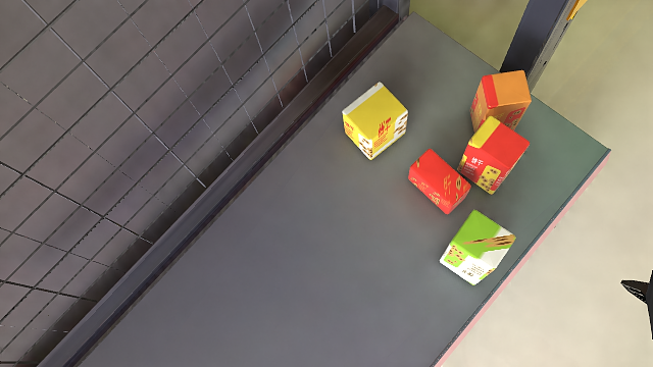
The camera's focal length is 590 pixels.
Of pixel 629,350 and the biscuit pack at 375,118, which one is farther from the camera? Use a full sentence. Seen from the camera, of the biscuit pack at 375,118 and pixel 629,350 the further one is pixel 629,350.
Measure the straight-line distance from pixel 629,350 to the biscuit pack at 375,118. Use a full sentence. As the crow flies, pixel 629,350 to the biscuit pack at 375,118 is 50.7 cm.
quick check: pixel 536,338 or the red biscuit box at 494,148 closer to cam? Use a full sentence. Between pixel 536,338 and the red biscuit box at 494,148, the lens is nearest to the red biscuit box at 494,148.
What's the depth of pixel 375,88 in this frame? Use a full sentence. The depth at pixel 375,88 is 73.2 cm.
